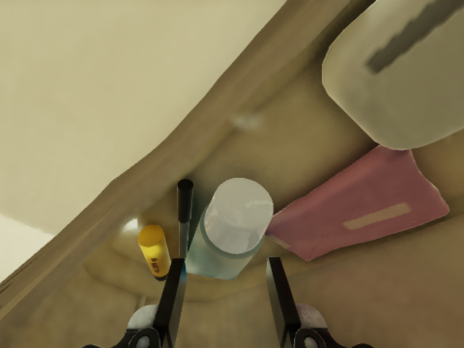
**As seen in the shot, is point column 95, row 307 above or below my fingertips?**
Below

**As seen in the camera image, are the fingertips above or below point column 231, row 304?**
Above

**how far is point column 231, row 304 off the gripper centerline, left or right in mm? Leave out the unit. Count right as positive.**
+5

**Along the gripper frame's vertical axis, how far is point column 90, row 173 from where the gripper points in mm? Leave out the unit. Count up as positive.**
+62

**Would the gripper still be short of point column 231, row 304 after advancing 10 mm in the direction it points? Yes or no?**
Yes

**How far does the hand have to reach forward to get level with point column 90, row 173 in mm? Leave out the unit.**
6

